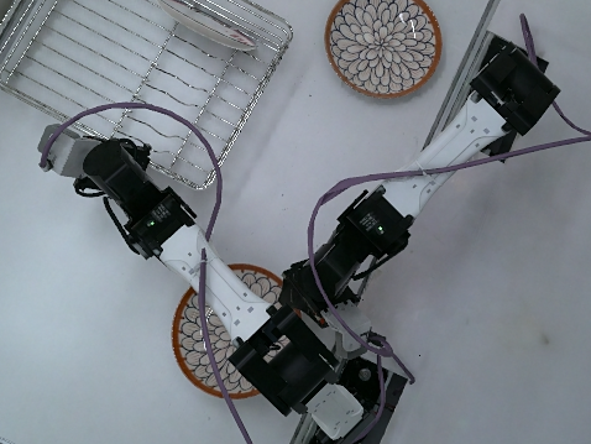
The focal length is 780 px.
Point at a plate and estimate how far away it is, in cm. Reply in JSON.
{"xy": [403, 51], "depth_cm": 136.9}
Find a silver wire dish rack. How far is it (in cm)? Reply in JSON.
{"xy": [224, 153], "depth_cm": 123.7}
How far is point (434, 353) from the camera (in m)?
1.304
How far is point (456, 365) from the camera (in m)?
1.305
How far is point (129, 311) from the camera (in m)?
1.268
